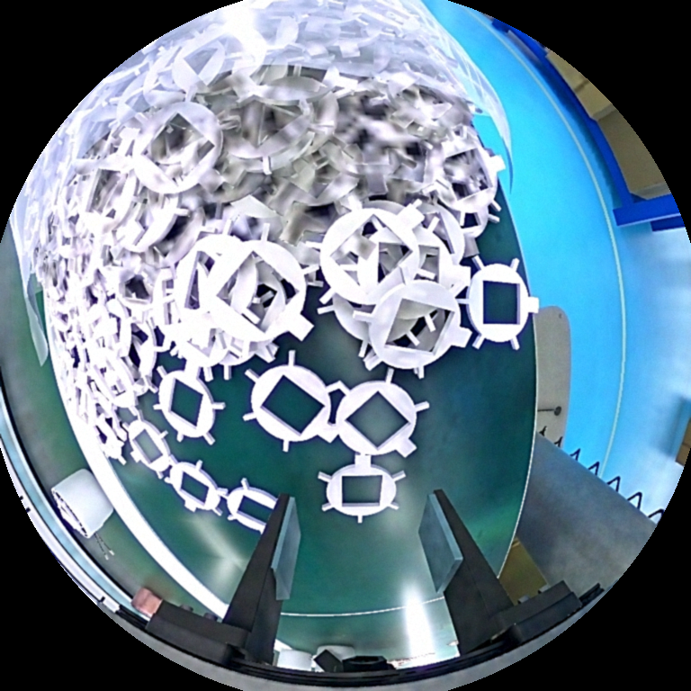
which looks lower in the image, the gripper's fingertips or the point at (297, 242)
the gripper's fingertips
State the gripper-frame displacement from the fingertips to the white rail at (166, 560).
left by 20.0 cm / down by 15.8 cm / forward by 2.6 cm
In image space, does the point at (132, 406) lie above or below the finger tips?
above
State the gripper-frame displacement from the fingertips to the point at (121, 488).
left by 20.4 cm / down by 5.1 cm / forward by 2.7 cm
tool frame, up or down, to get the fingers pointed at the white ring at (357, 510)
down
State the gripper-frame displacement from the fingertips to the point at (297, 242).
left by 2.6 cm / up by 11.9 cm / forward by 1.4 cm
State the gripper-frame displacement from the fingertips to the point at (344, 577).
left by 0.9 cm / down by 10.9 cm / forward by 2.5 cm
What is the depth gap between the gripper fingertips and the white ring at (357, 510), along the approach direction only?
2.2 cm
